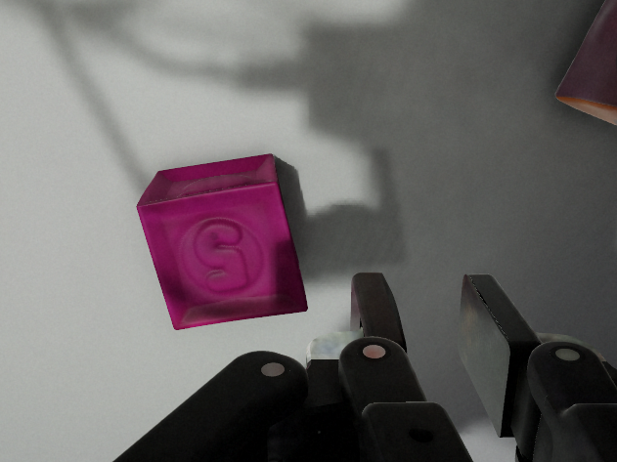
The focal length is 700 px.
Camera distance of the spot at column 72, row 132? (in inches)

Around 12 in.

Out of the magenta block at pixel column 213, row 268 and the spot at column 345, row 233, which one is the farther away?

The spot at column 345, row 233.

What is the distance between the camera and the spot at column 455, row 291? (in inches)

Around 13 in.

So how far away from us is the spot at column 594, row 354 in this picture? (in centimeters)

Around 13 cm.

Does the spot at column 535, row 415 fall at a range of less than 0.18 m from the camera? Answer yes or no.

Yes.

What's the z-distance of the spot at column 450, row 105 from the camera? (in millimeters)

Around 304 mm.

